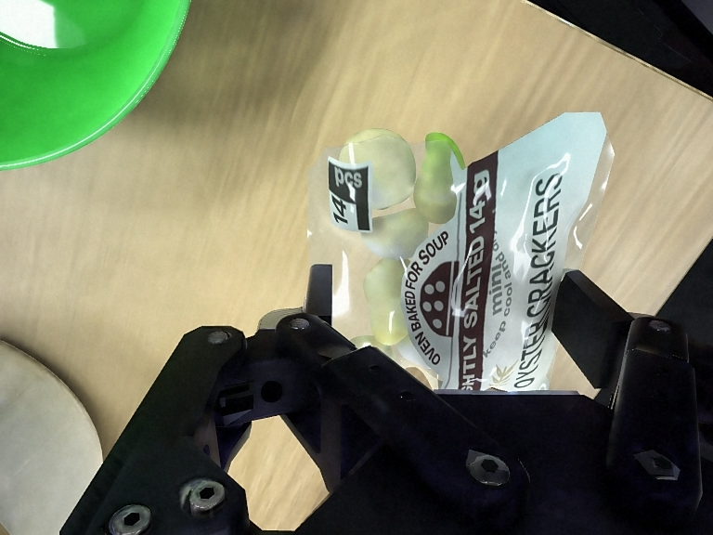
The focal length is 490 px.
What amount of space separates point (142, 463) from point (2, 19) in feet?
0.674

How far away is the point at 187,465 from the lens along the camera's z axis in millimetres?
75

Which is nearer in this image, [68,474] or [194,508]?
[194,508]

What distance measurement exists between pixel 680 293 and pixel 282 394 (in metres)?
1.235

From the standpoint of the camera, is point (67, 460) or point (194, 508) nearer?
point (194, 508)

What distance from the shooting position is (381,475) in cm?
7.7

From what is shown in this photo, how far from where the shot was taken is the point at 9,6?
0.192 m

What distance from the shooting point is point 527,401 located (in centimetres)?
9.5

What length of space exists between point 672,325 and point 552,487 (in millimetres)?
67

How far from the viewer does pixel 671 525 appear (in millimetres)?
69

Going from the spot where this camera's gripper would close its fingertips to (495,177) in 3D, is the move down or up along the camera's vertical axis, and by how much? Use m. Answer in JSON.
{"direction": "up", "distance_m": 0.030}

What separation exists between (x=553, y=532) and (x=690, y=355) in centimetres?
7.3

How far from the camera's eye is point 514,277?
14.6 cm

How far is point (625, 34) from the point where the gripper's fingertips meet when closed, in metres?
0.854

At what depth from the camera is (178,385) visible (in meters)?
0.092

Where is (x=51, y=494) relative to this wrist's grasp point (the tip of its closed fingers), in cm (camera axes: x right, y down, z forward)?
(-17.0, 10.0, 5.6)

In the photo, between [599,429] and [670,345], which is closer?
[599,429]

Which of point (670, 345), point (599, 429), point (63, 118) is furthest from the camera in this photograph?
point (63, 118)

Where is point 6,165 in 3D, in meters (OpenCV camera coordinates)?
(-0.110, -0.032, 0.153)

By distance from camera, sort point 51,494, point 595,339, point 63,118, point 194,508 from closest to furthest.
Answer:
point 194,508
point 595,339
point 63,118
point 51,494

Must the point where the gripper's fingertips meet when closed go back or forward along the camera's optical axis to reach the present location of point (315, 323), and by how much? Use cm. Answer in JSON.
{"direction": "back", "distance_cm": 5.5}

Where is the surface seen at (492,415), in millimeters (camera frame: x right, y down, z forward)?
(25, 28, 91)

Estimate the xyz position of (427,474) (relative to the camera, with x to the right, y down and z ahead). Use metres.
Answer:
(0.011, 0.031, 0.073)

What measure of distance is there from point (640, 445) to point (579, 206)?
8.8 centimetres

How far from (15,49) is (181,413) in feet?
0.627

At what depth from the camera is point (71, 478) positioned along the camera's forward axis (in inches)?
9.53

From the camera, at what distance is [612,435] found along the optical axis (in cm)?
8.0
